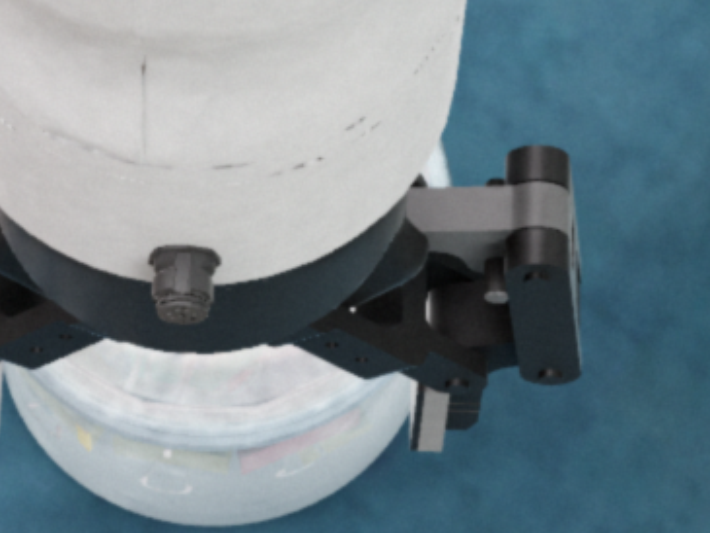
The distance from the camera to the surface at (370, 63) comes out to 21 in.
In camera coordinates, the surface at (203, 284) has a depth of 23 in.
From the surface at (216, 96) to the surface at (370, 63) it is 1 in.
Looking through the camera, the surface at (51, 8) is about 20 in away.
